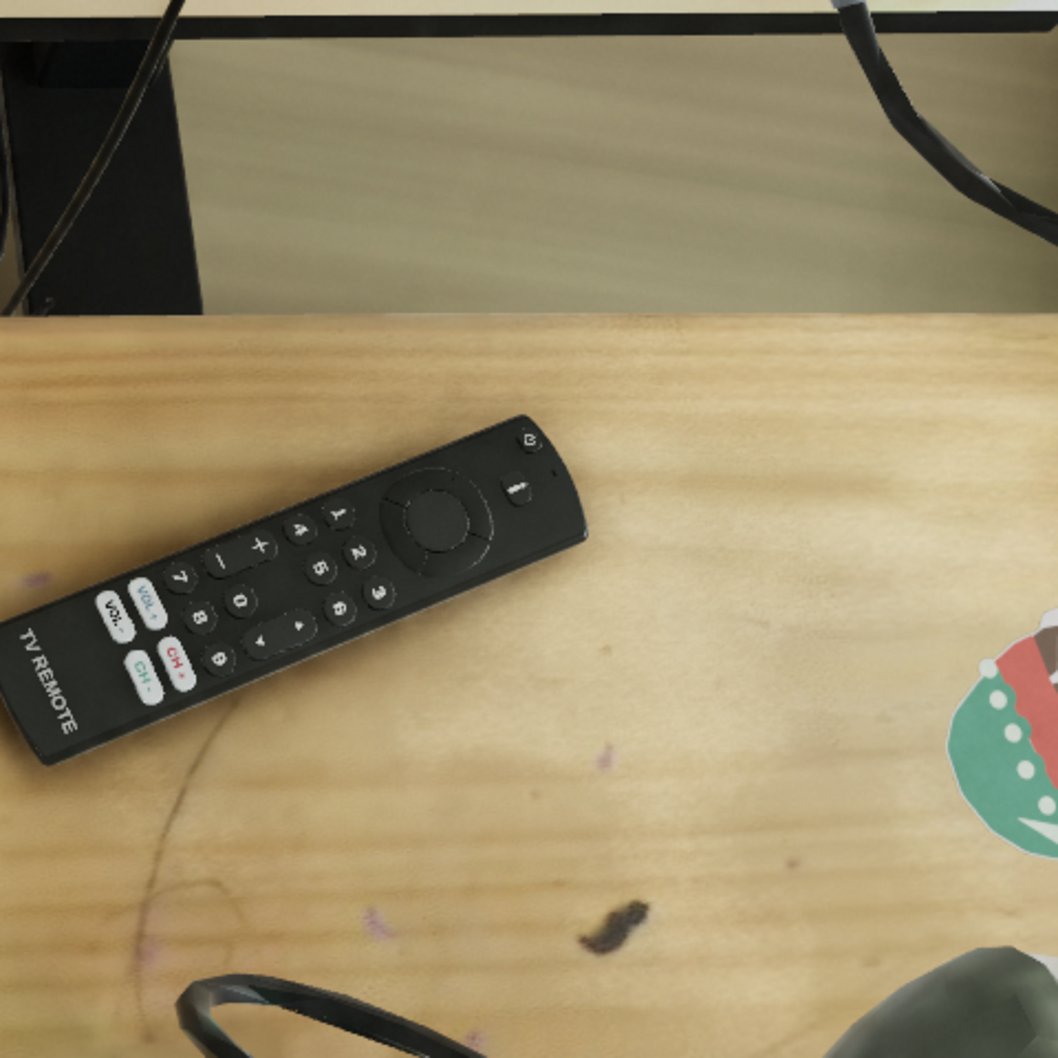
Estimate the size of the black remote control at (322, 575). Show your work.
Physical span ~ 15.7 cm
Edge pixels: (3, 703), (570, 476)
Span in the image = sqrt((570 - 3)**2 + (703 - 476)**2) = 611 px
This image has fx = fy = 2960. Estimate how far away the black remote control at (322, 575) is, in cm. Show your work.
Distance from the camera = focal length * physical span / span in the image = 2960 * 15.7 / 611 = 76.1 cm
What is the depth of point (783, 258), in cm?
190.7
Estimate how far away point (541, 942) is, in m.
0.741
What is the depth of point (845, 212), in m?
1.930
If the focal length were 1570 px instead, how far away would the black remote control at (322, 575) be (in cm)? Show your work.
Distance from the camera = focal length * physical span / span in the image = 1570 * 15.7 / 611 = 40.3 cm
